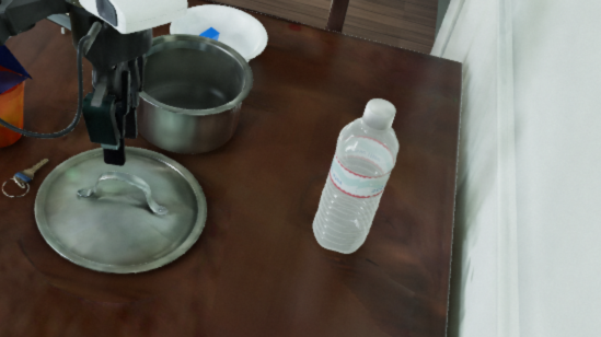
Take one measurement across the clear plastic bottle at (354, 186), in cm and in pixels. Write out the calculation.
Real size: about 6.1 cm
Edges: (327, 177), (381, 195)
Size in pixels = sqrt((381 - 327)^2 + (195 - 177)^2) = 57 px
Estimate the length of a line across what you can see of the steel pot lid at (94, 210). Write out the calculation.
Real size: about 19.1 cm
Edges: (35, 210), (206, 210)
Size in pixels = 206 - 35 = 171 px
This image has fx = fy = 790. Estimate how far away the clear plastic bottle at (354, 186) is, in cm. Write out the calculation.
Depth = focal length * real size / size in pixels = 790 * 6.1 / 57 = 84.5 cm
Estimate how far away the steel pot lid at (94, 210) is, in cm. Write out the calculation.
Depth = focal length * real size / size in pixels = 790 * 19.1 / 171 = 88.2 cm
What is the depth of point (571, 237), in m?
0.621
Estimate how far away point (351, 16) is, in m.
2.614
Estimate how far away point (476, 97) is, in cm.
108.7
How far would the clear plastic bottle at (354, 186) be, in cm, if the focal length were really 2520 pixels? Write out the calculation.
Depth = focal length * real size / size in pixels = 2520 * 6.1 / 57 = 269.7 cm
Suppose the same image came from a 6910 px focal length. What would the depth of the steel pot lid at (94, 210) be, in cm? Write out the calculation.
Depth = focal length * real size / size in pixels = 6910 * 19.1 / 171 = 771.8 cm
